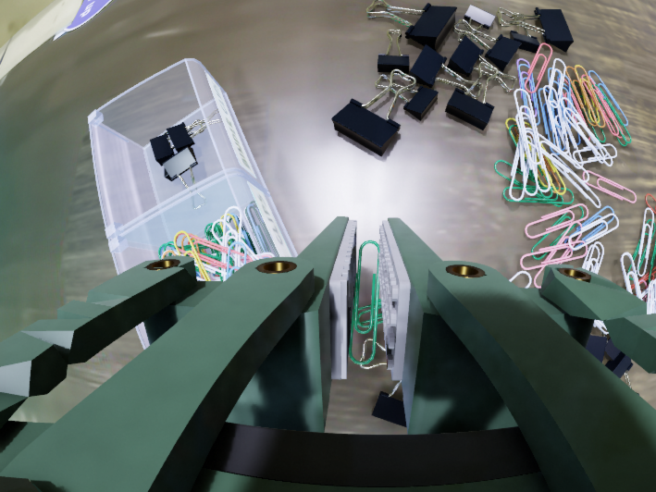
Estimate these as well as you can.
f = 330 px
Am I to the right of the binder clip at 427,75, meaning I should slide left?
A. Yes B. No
B
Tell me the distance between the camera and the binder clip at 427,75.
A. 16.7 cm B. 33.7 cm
A
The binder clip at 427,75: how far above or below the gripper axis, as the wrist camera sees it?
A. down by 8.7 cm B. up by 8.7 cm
B
